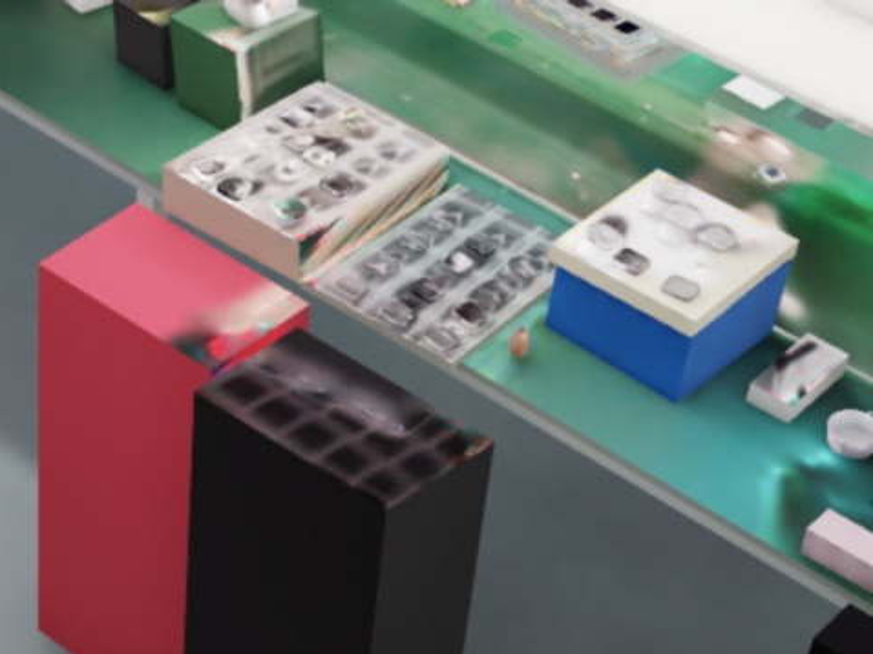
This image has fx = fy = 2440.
**I need the width of the small white box @ (820, 366).
1. 0.07 m 2. 0.03 m**
1

**Could you work out the distance between the blue box @ (744, 284) and the pale pink block @ (820, 537)?
1. 0.38 m 2. 1.04 m 3. 1.72 m 4. 0.63 m**
1

**Check which of the clear tray @ (561, 15) and the blue box @ (744, 284) is farther from the camera.
1. the clear tray 2. the blue box**
1

